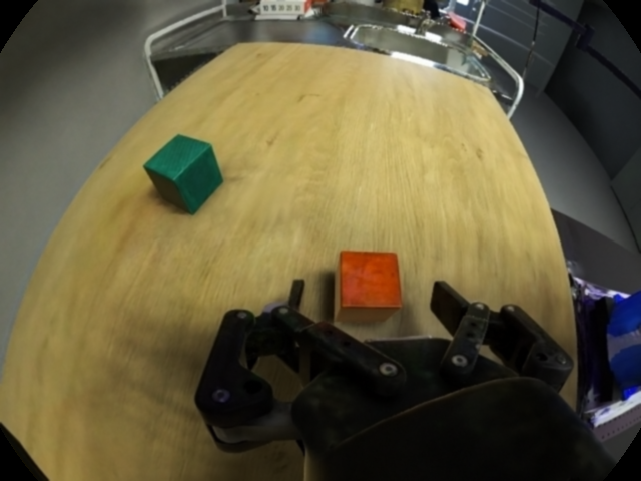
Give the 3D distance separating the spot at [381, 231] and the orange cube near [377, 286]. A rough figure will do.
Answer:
Taking depth into account, the spot at [381, 231] and the orange cube near [377, 286] are 3 inches apart.
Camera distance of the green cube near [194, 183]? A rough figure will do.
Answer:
The green cube near [194, 183] lies at roughly 8 inches from the camera.
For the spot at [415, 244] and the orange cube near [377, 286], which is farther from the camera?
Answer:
Of the spot at [415, 244] and the orange cube near [377, 286], the more distant from the viewpoint is the spot at [415, 244].
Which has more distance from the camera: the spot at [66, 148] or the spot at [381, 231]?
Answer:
Looking at the spot at [381, 231] and the spot at [66, 148], the one further back is the spot at [66, 148].
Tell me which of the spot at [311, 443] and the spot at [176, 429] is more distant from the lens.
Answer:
Between the spot at [311, 443] and the spot at [176, 429], the object deeper in the scene is the spot at [176, 429].
